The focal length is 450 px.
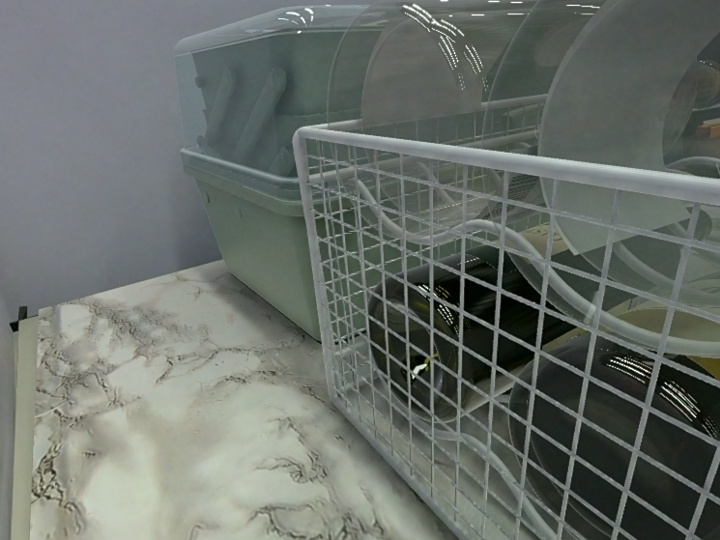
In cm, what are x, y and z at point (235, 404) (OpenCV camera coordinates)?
(-7.3, 7.9, 26.2)

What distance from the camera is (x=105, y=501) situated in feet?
0.675

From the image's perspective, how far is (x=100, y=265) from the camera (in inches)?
18.26

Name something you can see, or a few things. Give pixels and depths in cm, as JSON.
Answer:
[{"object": "white wire rack", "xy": [615, 180], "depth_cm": 8.9}]

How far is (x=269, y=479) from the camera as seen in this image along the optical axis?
211 mm

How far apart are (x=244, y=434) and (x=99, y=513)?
7.1cm

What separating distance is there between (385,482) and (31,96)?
430 millimetres

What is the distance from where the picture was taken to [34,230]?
1.379 ft

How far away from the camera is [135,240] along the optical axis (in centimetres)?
47.6

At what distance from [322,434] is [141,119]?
372mm

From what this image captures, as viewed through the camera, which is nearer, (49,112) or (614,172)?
(614,172)

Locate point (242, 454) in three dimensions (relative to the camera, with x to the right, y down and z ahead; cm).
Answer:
(-6.0, 9.3, 22.7)

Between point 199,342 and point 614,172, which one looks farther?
point 199,342

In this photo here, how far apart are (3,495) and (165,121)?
13.89 inches

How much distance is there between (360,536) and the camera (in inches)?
7.20

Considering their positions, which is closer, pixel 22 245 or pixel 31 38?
pixel 31 38

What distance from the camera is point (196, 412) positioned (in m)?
0.258

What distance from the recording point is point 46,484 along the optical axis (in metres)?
0.217
